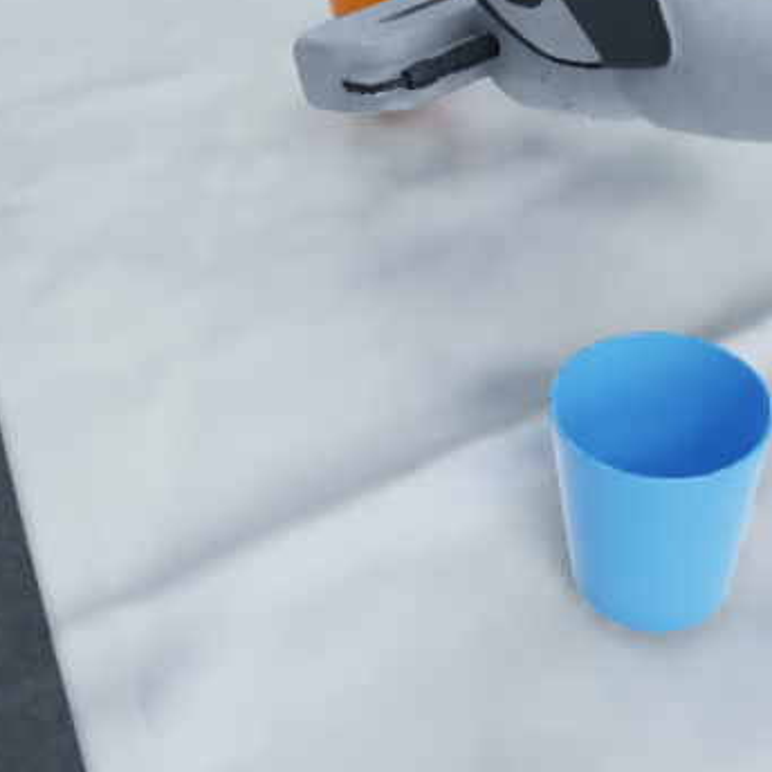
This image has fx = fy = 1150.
Q1. Before I go further, how long is the blue cup at [676, 409]? Tell me briefly.
A1. 9.3cm end to end.

Q2. Quick check: width of the blue cup at [676, 409]? Tell me briefly.
A2. My estimate is 5.7cm.

